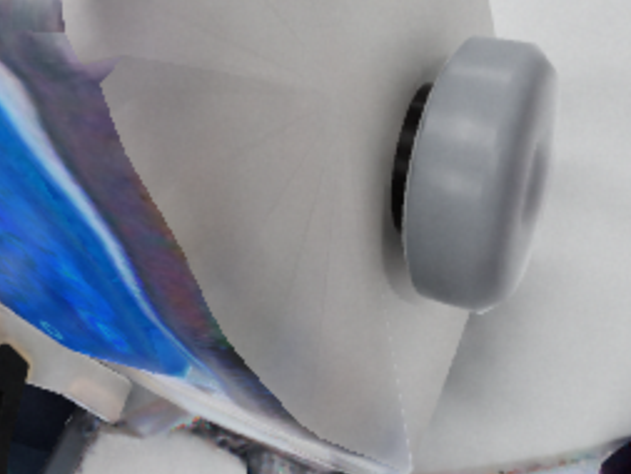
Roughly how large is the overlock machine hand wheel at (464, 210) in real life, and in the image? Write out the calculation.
Real size ~ 6.0 cm
Edges: (446, 304), (499, 37)
Size in the image = sqrt((499 - 446)**2 + (304 - 37)**2) = 272 px
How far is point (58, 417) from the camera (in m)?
0.41
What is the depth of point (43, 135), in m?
0.08
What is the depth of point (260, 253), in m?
0.10
